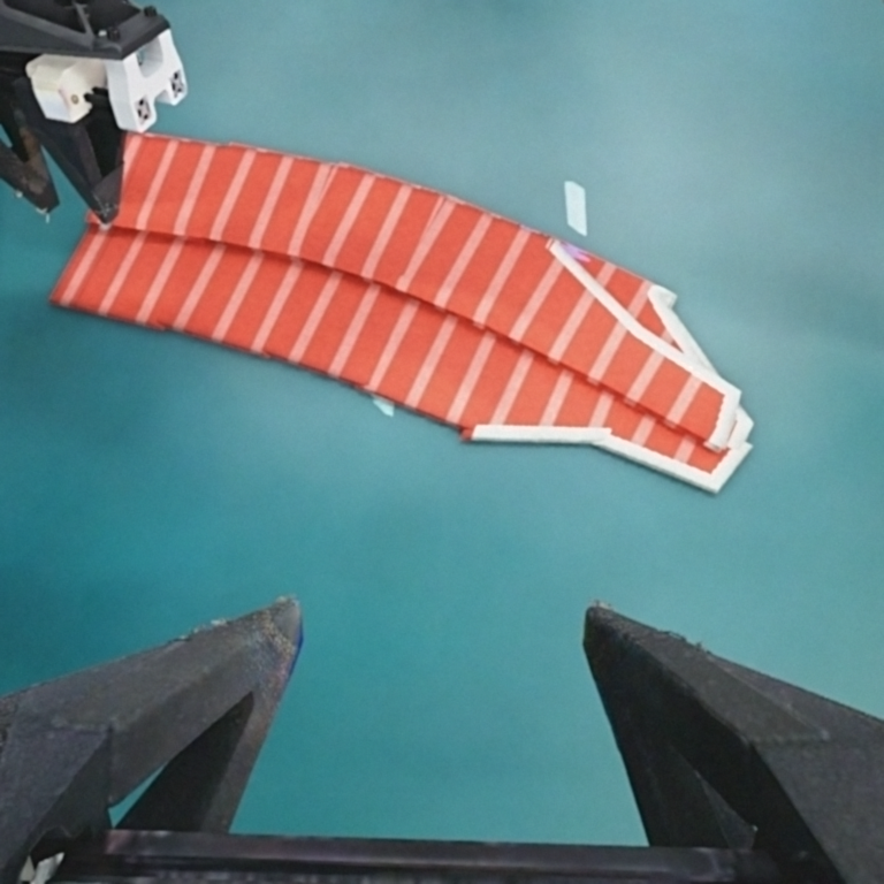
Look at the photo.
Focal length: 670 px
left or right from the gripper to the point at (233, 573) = Left.
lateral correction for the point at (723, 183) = Right.
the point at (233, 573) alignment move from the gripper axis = 117 millimeters to the left; 98 millimeters down.
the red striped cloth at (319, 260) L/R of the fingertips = Left.
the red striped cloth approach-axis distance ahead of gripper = 293 millimeters.
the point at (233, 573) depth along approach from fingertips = 175 millimeters.
